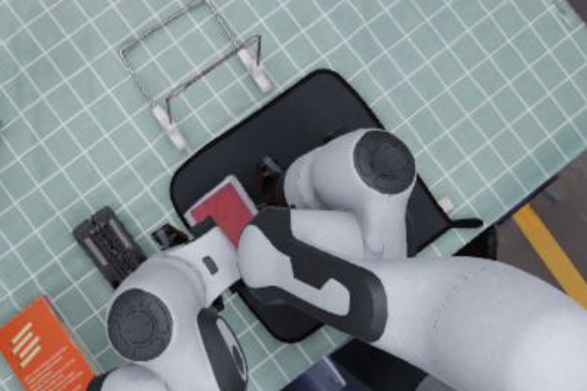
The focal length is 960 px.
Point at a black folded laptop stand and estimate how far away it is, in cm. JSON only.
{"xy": [104, 265], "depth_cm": 128.4}
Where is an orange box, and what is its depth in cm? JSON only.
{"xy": [68, 372], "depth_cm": 123.8}
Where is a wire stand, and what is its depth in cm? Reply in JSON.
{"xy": [162, 117], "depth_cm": 131.6}
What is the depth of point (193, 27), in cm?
134.0
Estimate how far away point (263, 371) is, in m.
1.297
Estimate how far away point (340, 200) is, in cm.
100.5
